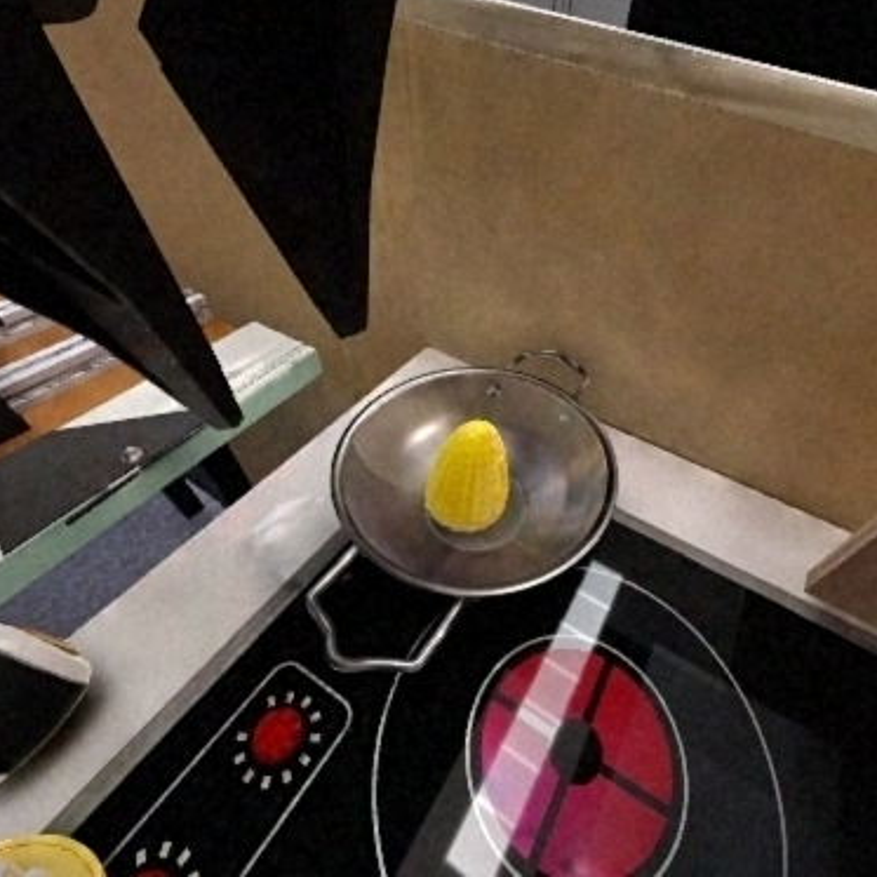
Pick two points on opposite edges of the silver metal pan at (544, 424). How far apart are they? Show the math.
Actual size ≈ 11.3 cm
Opposite edges: (305, 595), (584, 406)
Size in pixels = √((584 − 305)² + (595 − 406)²) = 337 px
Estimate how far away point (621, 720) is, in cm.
12.5
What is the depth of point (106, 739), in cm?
11.8
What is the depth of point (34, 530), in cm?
19.2
